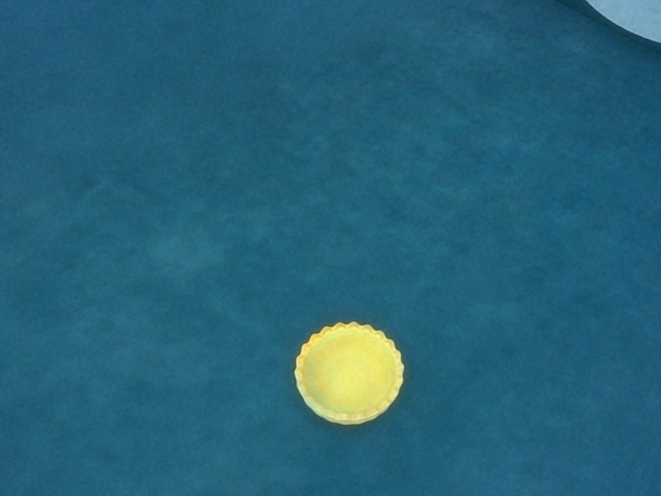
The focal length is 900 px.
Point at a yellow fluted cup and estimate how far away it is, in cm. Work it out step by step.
Position in the image: (340, 386)
Edge pixels: (310, 337), (387, 408)
Size in the image = √((387 - 310)² + (408 - 337)²) = 105 px
Real size ≈ 4.7 cm
Depth = focal length · real size / size in the image = 900 · 4.7 / 105 = 40.3 cm
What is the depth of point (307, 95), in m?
0.50
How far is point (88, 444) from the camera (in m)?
0.38
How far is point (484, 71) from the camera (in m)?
0.53
